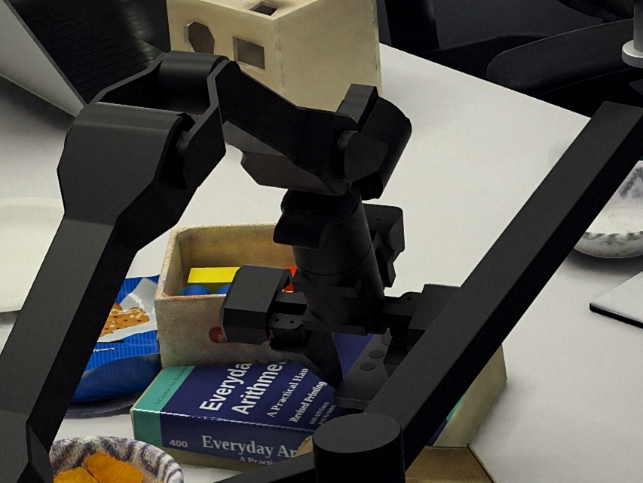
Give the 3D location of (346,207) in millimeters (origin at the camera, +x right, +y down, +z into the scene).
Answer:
(17, -23, 2070)

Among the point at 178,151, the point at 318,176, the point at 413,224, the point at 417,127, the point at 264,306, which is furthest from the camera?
the point at 417,127

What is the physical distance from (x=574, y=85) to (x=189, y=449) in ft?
3.76

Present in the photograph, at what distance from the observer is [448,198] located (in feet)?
8.71

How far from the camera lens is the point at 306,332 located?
85.95 inches

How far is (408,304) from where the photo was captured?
2161mm

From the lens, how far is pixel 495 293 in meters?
1.30

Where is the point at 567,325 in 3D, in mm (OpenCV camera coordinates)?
(201, 69, 2422)

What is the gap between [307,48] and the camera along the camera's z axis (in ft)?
8.94

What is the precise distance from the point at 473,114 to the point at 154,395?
0.66 m

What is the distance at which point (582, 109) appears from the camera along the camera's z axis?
11.845 feet

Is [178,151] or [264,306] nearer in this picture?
[178,151]

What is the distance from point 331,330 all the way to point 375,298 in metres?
0.04

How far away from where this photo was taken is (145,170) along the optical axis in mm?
1780

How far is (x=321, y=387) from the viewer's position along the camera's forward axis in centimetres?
226.4

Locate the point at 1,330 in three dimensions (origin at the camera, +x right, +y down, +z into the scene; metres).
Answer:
(-0.265, 0.074, 2.450)

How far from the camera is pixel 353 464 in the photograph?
1.23 m

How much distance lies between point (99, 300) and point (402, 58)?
1.23 metres

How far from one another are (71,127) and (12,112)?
3.583 ft

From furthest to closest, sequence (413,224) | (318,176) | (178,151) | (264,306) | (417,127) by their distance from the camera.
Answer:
(417,127)
(413,224)
(264,306)
(318,176)
(178,151)

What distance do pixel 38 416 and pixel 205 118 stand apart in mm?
224

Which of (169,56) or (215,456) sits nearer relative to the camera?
(169,56)

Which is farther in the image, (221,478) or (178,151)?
(221,478)
